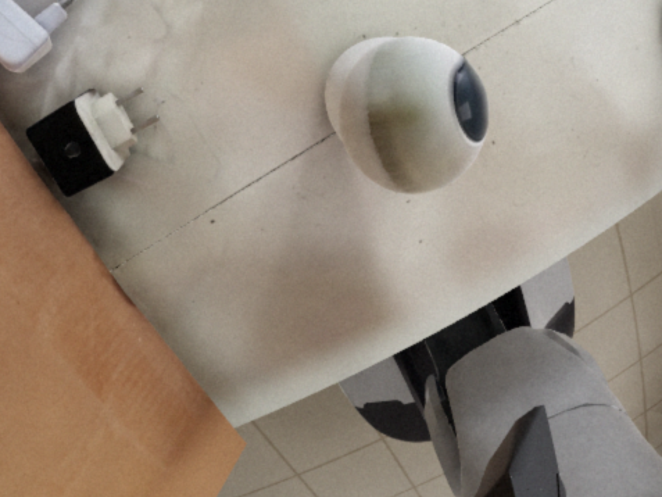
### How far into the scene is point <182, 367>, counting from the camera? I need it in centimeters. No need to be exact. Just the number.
37

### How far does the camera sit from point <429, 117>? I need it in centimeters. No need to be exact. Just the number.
23

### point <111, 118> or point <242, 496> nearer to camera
point <111, 118>

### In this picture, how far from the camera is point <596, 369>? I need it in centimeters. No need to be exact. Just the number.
63

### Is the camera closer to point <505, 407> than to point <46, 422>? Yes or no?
no

